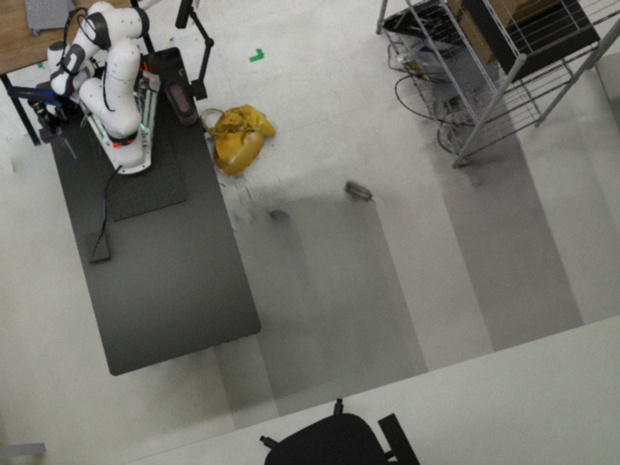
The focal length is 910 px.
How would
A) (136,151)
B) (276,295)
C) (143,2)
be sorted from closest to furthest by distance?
(136,151) → (276,295) → (143,2)

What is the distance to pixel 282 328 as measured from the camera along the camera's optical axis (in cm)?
422.8

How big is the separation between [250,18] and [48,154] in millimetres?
1191

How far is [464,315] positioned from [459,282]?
0.153 metres

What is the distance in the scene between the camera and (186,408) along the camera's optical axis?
414.6cm

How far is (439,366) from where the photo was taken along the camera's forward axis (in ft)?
13.800

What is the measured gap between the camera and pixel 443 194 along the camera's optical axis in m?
4.373

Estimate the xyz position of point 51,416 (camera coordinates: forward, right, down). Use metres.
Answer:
(4.127, -1.167, 0.829)

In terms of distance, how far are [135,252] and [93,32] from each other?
37.00 inches

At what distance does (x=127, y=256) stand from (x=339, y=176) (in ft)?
4.041

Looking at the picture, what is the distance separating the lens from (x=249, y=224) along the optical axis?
14.191 ft

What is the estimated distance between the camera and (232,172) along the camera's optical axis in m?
4.358

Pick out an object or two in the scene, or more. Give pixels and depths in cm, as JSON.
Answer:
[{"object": "yellow bag", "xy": [244, 143], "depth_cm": 429.9}]

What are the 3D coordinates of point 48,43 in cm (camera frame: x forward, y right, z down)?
(374.2, -107.2, -77.1)

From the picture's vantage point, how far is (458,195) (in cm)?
437.4

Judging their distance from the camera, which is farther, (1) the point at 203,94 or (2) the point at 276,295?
(2) the point at 276,295

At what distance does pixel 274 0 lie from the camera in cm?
456.3

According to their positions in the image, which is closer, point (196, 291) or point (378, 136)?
point (196, 291)
